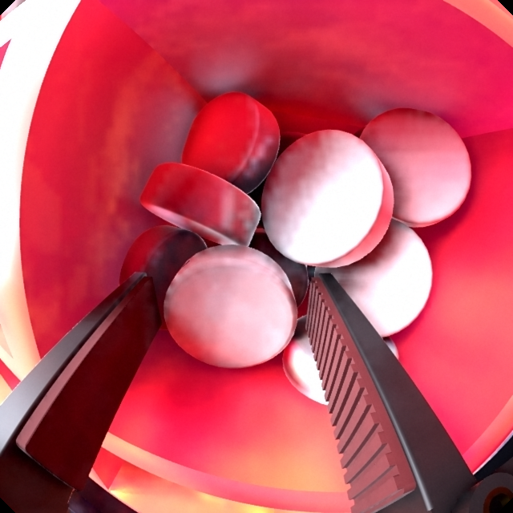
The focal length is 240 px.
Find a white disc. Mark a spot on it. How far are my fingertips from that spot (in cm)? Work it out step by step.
Where the fingertips would meet: pixel (230, 300), depth ≈ 8.7 cm
White disc: pixel (220, 325), depth ≈ 8.3 cm
Ahead = object depth − fingertip depth = 8.3 − 8.7 = -0.4 cm
Right of the fingertips ≈ -0.3 cm
Down from the fingertips ≈ 0.8 cm
Straight-line distance = √(ahead² + right² + down²) = √((-0.4)² + (-0.3)² + 0.8²) = 0.9 cm
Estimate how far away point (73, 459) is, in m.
0.026
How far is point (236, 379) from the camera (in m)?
0.087
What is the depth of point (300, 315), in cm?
13.9
